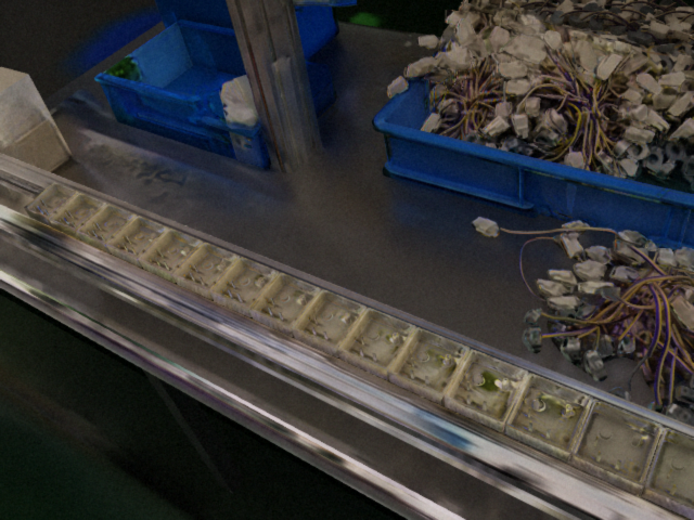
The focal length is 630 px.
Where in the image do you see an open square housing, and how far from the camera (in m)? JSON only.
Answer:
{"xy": [488, 377], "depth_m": 0.529}

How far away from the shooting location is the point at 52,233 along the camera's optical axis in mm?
751

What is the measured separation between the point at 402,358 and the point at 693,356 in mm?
296

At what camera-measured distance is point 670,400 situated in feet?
1.959

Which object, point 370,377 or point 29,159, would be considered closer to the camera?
point 370,377

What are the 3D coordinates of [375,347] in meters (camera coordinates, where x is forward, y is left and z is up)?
(0.567, -0.026, -0.079)

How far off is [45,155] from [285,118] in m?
0.434

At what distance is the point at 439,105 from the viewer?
0.863 metres

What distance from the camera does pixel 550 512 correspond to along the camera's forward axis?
47.5cm

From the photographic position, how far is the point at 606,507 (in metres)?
0.446

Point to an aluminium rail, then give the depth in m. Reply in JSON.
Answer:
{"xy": [440, 428], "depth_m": 0.506}

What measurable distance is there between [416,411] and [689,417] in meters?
0.269

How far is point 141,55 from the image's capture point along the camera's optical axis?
1.137 meters

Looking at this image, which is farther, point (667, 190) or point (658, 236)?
point (658, 236)

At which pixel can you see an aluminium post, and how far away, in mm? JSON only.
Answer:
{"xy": [274, 96], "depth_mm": 860}

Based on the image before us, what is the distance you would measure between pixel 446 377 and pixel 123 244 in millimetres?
387

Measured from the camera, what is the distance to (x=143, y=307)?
675 mm

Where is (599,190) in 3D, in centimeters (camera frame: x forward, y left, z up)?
(74.3, -29.7, 8.2)

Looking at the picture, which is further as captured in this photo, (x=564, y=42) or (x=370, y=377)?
(x=564, y=42)

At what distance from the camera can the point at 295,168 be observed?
3.134 ft
